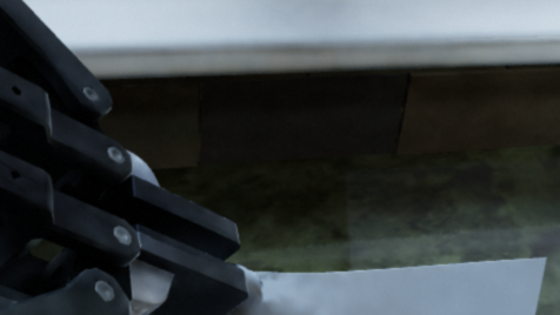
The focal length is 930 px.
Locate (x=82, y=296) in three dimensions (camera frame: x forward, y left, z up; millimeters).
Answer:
(193, 40, -28)

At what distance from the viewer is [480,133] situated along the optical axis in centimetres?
47.1

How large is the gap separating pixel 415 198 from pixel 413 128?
0.04 m

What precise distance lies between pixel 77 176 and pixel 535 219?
0.884ft

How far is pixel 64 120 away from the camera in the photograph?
22.4 centimetres

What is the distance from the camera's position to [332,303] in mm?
272

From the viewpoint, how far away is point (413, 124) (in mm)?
459

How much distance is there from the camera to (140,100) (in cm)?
42.1

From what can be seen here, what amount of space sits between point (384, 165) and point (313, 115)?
0.05m

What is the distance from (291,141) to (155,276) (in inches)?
9.22

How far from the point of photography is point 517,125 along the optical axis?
0.47 meters

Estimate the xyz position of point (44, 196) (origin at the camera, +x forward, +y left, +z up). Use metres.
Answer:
(0.197, 0.049, -0.008)

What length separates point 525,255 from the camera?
0.42 meters

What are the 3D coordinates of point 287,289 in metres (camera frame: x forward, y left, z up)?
(0.267, -0.002, -0.038)

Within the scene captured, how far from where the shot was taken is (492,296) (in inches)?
11.09

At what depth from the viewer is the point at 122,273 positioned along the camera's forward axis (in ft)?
0.71
